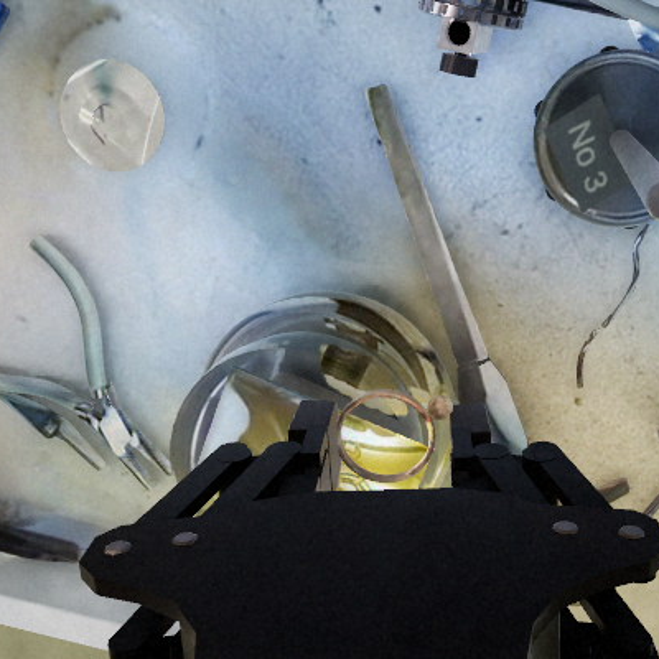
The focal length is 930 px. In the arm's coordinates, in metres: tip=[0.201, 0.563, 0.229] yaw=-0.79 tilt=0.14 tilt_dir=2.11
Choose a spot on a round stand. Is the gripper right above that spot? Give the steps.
Round stand: pixel (623, 107)
Spot straight below the gripper: (478, 256)
Offset right in the picture ≈ 0.059 m
Offset up in the picture ≈ 0.065 m
Picture right, in the arm's axes = (cos(yaw), sin(yaw)) = (cos(-0.79), sin(-0.79)) = (0.704, -0.710)
Picture up, in the arm's axes = (-sin(yaw), cos(yaw)) = (0.710, 0.704)
Move = offset right × picture right + offset up × picture up = 0.059 × (0.704, -0.710) + 0.065 × (0.710, 0.704) = (0.088, 0.004) m
Target = tip + move = (0.201, 0.563) + (0.088, 0.004) = (0.289, 0.567) m
Distance to move = √(0.088² + 0.004²) = 0.088 m
Lined up (within 0.02 m)? 0.088 ≥ 0.02, so no
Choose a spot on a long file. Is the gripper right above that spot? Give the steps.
Long file: pixel (417, 210)
Spot straight below the gripper: (478, 256)
Offset right in the picture ≈ -0.027 m
Offset up in the picture ≈ 0.021 m
Picture right, in the arm's axes = (cos(yaw), sin(yaw)) = (cos(-0.79), sin(-0.79)) = (0.704, -0.710)
Picture up, in the arm's axes = (-sin(yaw), cos(yaw)) = (0.710, 0.704)
Move = offset right × picture right + offset up × picture up = -0.027 × (0.704, -0.710) + 0.021 × (0.710, 0.704) = (-0.004, 0.034) m
Target = tip + move = (0.201, 0.563) + (-0.004, 0.034) = (0.197, 0.597) m
Distance to move = √((-0.004)² + 0.034²) = 0.034 m
Lined up (within 0.02 m)? 0.034 ≥ 0.02, so no
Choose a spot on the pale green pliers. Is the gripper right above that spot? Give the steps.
Pale green pliers: pixel (112, 432)
Spot straight below the gripper: (478, 256)
Offset right in the picture ≈ -0.178 m
Offset up in the picture ≈ -0.092 m
Picture right, in the arm's axes = (cos(yaw), sin(yaw)) = (cos(-0.79), sin(-0.79)) = (0.704, -0.710)
Picture up, in the arm's axes = (-sin(yaw), cos(yaw)) = (0.710, 0.704)
Move = offset right × picture right + offset up × picture up = -0.178 × (0.704, -0.710) + (-0.092) × (0.710, 0.704) = (-0.191, 0.062) m
Target = tip + move = (0.201, 0.563) + (-0.191, 0.062) = (0.010, 0.625) m
Distance to move = √((-0.191)² + 0.062²) = 0.201 m
Lined up (within 0.02 m)? 0.201 ≥ 0.02, so no
